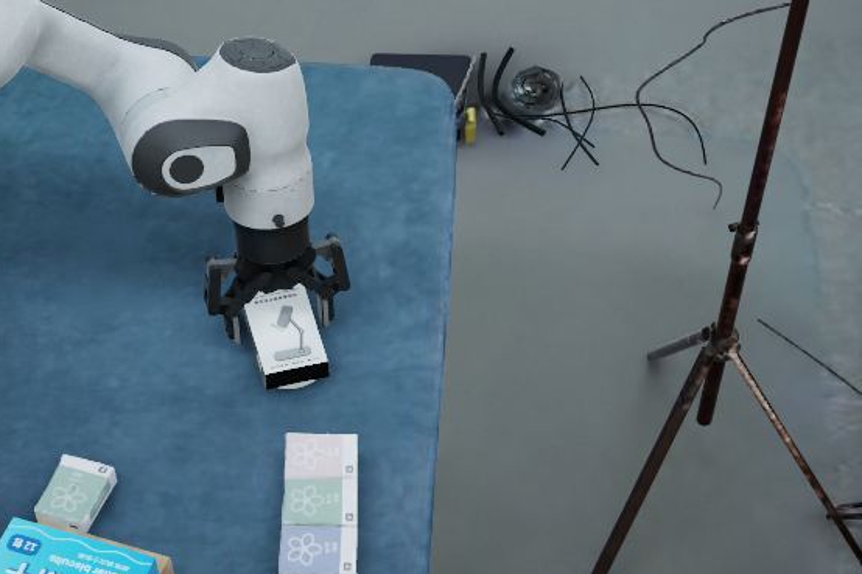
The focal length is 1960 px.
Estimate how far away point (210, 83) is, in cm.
180.9
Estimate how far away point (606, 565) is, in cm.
265.4
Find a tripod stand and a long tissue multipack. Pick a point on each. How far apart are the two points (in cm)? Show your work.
Tripod stand: pixel (727, 335), depth: about 245.9 cm
Long tissue multipack: pixel (322, 497), depth: about 188.1 cm
Offset across the image: about 51.6 cm
Depth offset = 245.9 - 188.1 = 57.8 cm
Distance = sqrt(offset across the image^2 + depth offset^2) = sqrt(51.6^2 + 57.8^2) = 77.5 cm
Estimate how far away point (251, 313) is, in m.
2.05
